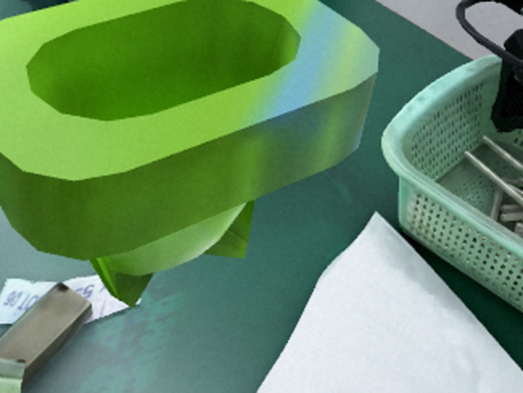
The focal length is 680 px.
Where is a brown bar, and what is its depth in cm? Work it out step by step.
Pixel: (36, 348)
Endpoints: (23, 314), (59, 350)
Size in the image = sqrt((59 - 23)^2 + (350 - 314)^2) = 51 px
Actual size: about 3.5 cm
Distance from the camera = focal length * actual size / size in the image = 680 * 3.5 / 51 = 46.7 cm
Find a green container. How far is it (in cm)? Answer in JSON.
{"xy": [168, 102], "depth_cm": 20.2}
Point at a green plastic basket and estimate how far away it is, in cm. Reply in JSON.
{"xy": [444, 200], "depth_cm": 45.5}
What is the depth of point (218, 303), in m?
0.492
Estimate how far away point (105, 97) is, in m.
0.190
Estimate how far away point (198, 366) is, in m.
0.453
